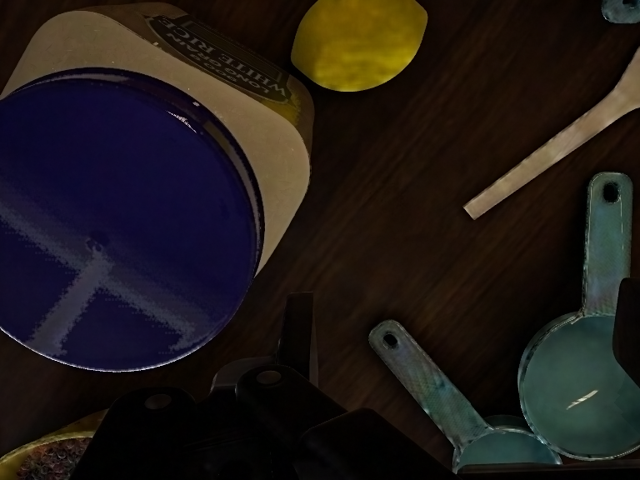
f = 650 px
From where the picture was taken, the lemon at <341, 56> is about 27.6 centimetres away.
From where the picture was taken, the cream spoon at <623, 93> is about 31.8 centimetres away.
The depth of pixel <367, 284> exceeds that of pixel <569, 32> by 5.0 centimetres.
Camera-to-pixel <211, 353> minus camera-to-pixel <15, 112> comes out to 20.7 centimetres.
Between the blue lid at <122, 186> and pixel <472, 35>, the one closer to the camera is the blue lid at <122, 186>.
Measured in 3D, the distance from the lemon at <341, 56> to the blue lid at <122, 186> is 13.0 centimetres.
